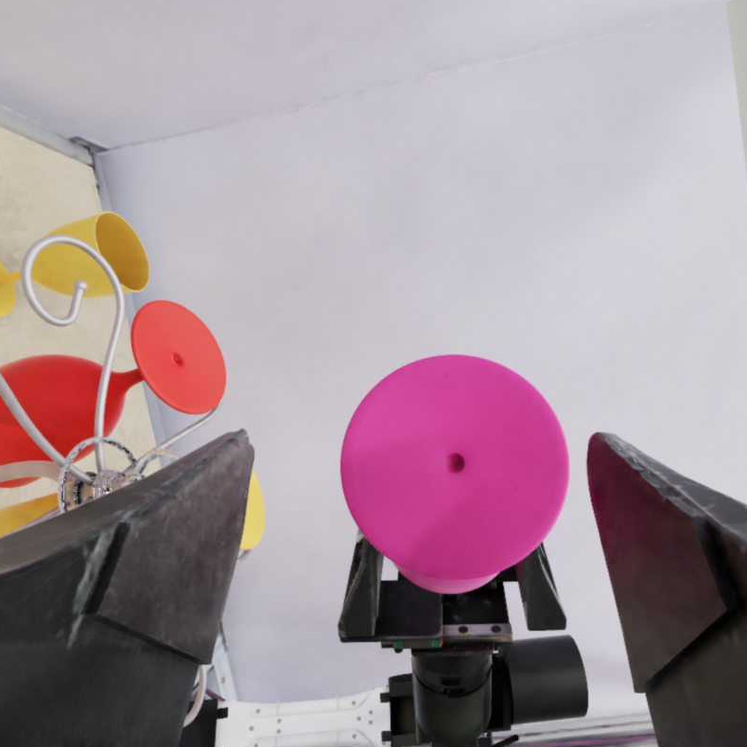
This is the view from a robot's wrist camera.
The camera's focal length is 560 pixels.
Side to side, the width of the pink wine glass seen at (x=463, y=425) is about 7.5 cm.
